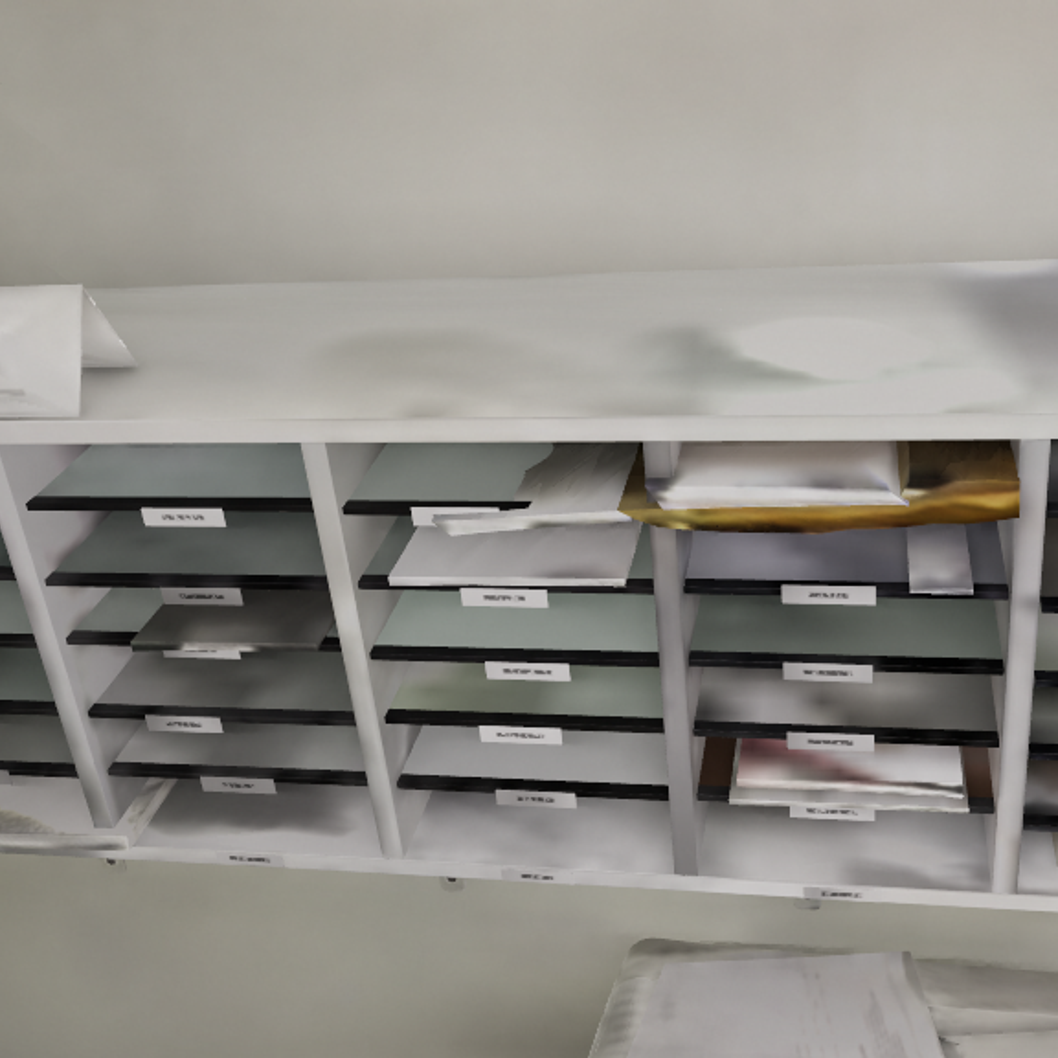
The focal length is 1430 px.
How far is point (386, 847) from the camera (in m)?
1.183
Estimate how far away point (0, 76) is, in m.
1.244
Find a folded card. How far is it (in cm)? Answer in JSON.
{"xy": [17, 338], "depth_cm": 105.2}
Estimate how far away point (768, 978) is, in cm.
134.3
